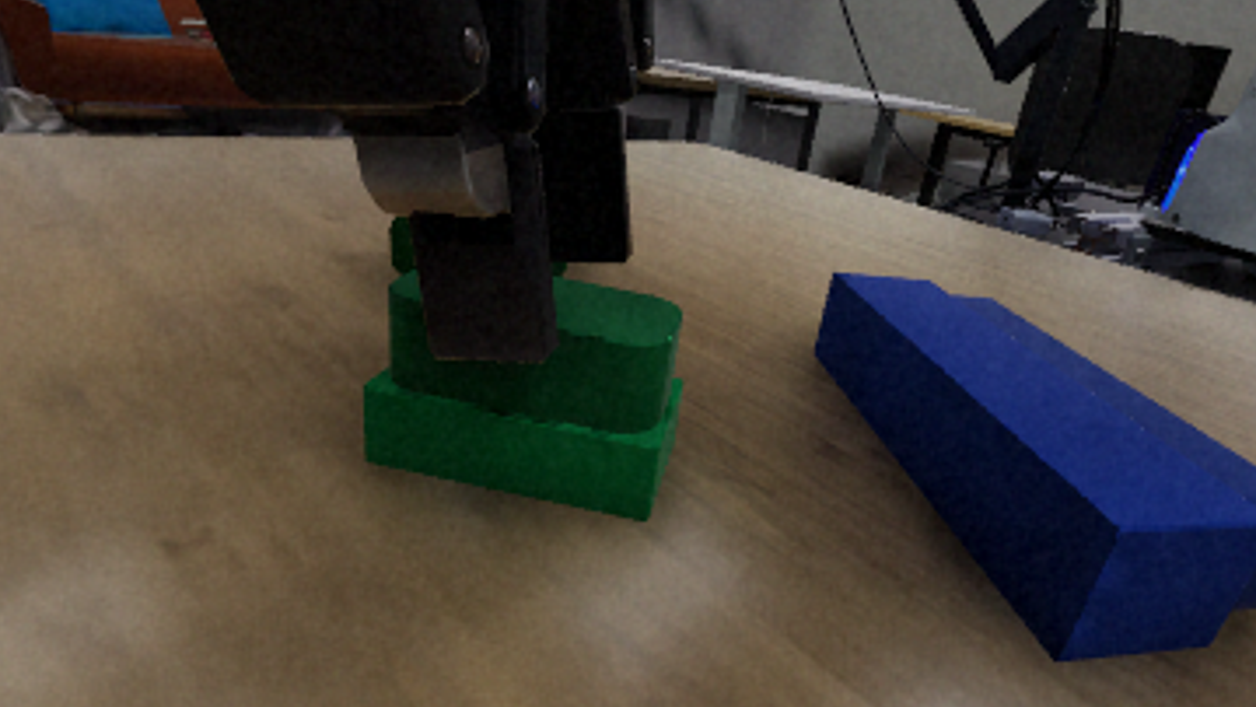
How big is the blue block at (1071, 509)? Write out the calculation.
Real span ≈ 12.7 cm
Endpoints: (815, 347), (1233, 612)
Apparent span = sqrt((1233 - 815)^2 + (612 - 347)^2) = 495 px
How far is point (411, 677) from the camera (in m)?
0.100
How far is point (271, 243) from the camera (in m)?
0.249
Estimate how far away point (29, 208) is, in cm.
24.2
